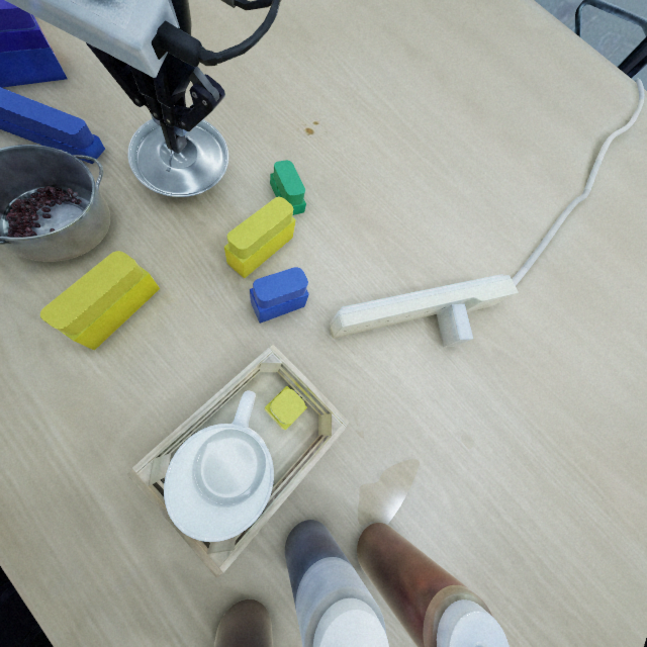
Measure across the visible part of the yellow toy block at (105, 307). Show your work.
True size ≈ 6.4 cm
Endpoints: (79, 279), (121, 324)
Apparent size = sqrt((121 - 79)^2 + (324 - 279)^2) = 62 px
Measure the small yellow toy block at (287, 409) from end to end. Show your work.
True size ≈ 2.9 cm
Endpoints: (275, 396), (296, 418)
Apparent size = sqrt((296 - 275)^2 + (418 - 396)^2) = 30 px
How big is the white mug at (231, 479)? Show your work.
True size ≈ 7.7 cm
Endpoints: (194, 434), (260, 514)
Apparent size = sqrt((260 - 194)^2 + (514 - 434)^2) = 104 px
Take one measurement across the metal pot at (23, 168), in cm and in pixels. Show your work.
True size ≈ 12.5 cm
Endpoints: (55, 148), (55, 261)
Apparent size = 261 - 148 = 113 px
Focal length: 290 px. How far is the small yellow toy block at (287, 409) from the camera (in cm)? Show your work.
Depth = focal length * true size / apparent size = 290 * 2.9 / 30 = 28.0 cm
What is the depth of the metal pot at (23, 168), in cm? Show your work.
Depth = focal length * true size / apparent size = 290 * 12.5 / 113 = 32.1 cm
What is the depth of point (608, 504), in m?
0.374
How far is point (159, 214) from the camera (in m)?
0.379
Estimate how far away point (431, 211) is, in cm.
48.1
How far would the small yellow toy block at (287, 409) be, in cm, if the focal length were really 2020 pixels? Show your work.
Depth = focal length * true size / apparent size = 2020 * 2.9 / 30 = 195.3 cm
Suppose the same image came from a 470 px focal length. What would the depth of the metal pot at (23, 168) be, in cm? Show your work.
Depth = focal length * true size / apparent size = 470 * 12.5 / 113 = 52.0 cm
